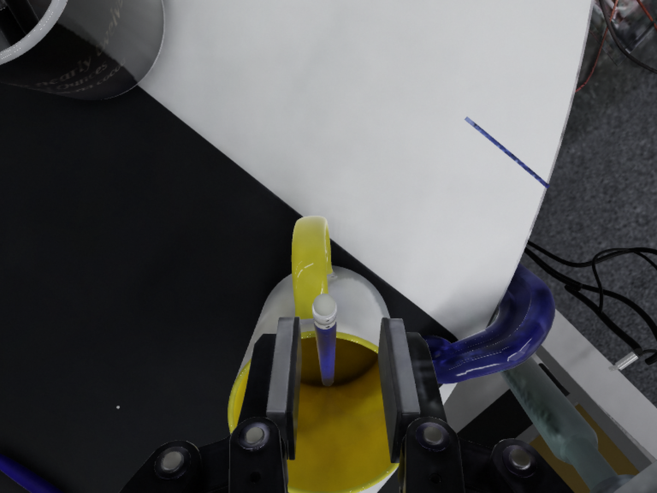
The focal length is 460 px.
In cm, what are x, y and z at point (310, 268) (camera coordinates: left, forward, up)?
(0.7, 19.1, -0.9)

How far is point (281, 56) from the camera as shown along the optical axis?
251 mm

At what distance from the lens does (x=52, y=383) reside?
0.987 ft

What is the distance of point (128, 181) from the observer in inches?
10.50

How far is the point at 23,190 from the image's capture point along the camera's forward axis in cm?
26.8

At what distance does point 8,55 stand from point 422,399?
0.568ft

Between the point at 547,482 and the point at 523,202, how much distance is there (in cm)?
20.1

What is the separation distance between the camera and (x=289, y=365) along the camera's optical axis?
12.6cm

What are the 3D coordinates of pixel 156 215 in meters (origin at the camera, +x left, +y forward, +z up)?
(0.103, 0.272, 0.019)

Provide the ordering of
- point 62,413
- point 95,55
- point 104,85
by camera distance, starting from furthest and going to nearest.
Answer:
point 62,413
point 104,85
point 95,55

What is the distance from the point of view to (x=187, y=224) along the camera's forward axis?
27.3 centimetres

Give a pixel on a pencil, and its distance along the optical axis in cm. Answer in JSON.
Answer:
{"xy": [327, 332], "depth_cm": 14.1}

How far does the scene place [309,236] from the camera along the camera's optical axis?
0.202m

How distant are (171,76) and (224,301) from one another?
135mm

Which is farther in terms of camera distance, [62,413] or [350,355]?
[62,413]

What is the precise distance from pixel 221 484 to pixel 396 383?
49 mm

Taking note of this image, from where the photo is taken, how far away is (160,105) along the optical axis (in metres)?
0.256

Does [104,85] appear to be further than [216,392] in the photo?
No
